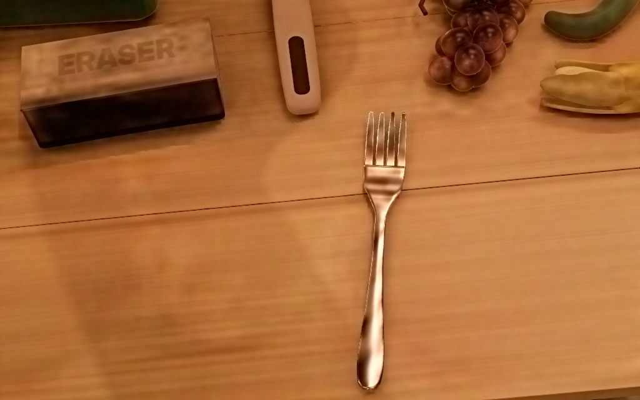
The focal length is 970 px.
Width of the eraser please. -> 2.7 inches
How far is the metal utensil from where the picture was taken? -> 24.4 inches
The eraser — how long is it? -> 5.1 inches
